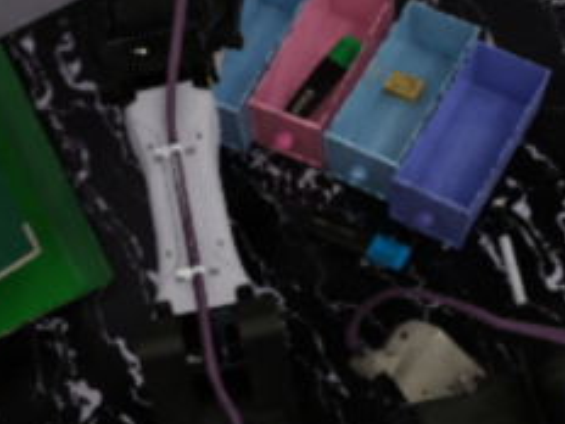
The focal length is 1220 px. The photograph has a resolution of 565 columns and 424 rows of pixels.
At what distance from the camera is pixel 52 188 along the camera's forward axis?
120.7 cm

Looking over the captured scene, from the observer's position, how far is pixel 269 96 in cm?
120.0

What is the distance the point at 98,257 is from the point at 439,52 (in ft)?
1.299

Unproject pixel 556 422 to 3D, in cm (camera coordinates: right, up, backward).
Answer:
(15.8, -12.2, -71.9)

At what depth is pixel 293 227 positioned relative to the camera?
118.0 cm

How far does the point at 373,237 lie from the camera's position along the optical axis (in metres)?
1.154

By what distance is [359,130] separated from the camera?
122.1 centimetres

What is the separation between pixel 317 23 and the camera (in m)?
1.258

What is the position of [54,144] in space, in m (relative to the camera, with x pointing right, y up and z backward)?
(-0.233, 0.069, -1.237)

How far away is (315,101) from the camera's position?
1.220 meters

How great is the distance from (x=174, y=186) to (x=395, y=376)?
21.8cm

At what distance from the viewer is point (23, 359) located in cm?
113.4

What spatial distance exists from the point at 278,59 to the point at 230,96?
8.2cm
